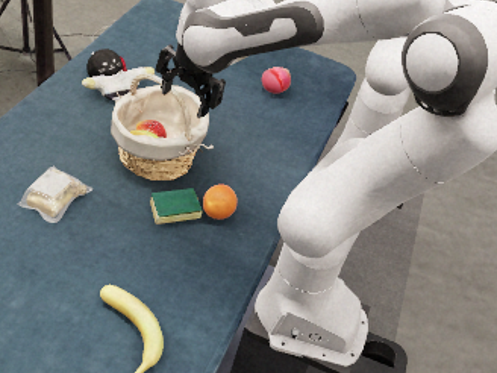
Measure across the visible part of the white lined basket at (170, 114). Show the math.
Real span: about 22.8 cm
Opposite edges: (122, 162), (192, 92)
Span in the image = sqrt((192 - 122)^2 + (162 - 92)^2) = 99 px
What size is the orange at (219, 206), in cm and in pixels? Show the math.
Real span: about 7.5 cm
Opposite edges: (219, 184), (219, 219)
Span in the image = 219 - 184 = 35 px
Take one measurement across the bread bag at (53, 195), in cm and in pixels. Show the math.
Real span: about 9.0 cm
Opposite edges: (38, 179), (66, 209)
Span in the image = sqrt((66 - 38)^2 + (209 - 179)^2) = 41 px
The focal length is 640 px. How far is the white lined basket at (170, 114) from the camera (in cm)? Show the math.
Depth = focal length * real span / span in the image = 640 * 22.8 / 99 = 147.4 cm
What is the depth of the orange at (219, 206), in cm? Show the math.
Depth = focal length * real span / span in the image = 640 * 7.5 / 35 = 137.1 cm
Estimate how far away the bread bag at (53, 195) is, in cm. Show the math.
Depth = focal length * real span / span in the image = 640 * 9.0 / 41 = 140.5 cm
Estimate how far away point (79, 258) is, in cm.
125.8
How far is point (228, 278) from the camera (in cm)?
129.3
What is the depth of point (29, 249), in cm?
125.1
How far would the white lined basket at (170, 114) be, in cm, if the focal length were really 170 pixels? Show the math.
Depth = focal length * real span / span in the image = 170 * 22.8 / 99 = 39.2 cm
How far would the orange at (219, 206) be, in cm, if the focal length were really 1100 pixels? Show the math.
Depth = focal length * real span / span in the image = 1100 * 7.5 / 35 = 235.7 cm
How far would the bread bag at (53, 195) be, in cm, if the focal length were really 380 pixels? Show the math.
Depth = focal length * real span / span in the image = 380 * 9.0 / 41 = 83.4 cm
